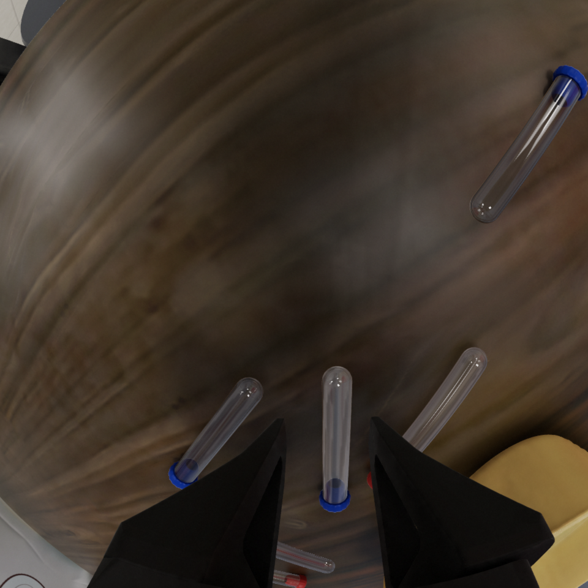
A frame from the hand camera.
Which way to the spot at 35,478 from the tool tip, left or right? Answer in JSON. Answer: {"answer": "left"}
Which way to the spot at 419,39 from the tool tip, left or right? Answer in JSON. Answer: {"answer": "right"}
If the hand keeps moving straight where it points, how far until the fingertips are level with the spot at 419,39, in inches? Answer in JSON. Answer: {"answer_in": 0.6}
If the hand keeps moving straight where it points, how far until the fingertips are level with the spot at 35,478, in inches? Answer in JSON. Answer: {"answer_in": 0.7}
